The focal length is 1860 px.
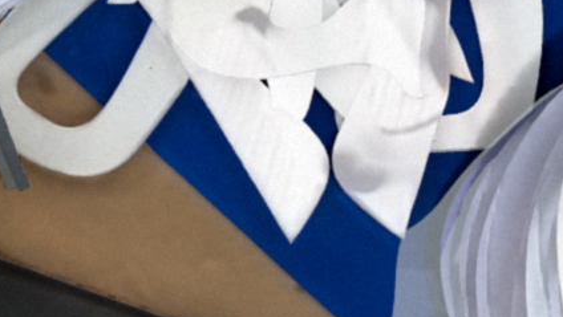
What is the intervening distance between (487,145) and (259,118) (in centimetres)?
7.2

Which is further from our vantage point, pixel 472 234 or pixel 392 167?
pixel 392 167

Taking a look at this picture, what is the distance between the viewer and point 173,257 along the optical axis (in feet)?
1.88

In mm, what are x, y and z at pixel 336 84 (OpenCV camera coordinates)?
(17, -23, 585)

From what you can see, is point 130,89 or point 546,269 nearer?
point 546,269

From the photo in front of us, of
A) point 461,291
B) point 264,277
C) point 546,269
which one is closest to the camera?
point 546,269

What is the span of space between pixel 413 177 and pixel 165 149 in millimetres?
80

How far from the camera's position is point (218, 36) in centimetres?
59.0

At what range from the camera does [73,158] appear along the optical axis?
1.913 ft

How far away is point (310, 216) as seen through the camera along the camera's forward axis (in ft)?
1.89

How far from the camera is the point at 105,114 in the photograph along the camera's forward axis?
0.59 metres

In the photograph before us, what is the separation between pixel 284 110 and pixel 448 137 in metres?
0.05

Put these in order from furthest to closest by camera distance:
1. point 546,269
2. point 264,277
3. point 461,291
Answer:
point 264,277
point 461,291
point 546,269

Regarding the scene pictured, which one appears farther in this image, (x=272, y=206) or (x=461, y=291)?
(x=272, y=206)

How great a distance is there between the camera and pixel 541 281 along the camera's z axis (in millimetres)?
479

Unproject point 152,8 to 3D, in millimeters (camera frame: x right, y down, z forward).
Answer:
(-42, -48, 598)

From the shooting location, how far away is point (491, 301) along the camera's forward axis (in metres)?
0.52

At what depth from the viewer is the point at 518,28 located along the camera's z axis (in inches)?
23.38

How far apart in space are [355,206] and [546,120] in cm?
7.2

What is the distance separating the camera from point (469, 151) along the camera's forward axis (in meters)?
0.58

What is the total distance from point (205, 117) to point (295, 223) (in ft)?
0.16

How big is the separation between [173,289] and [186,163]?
1.70 inches

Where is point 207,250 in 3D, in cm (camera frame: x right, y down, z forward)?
(-2.3, 2.8, 57.2)
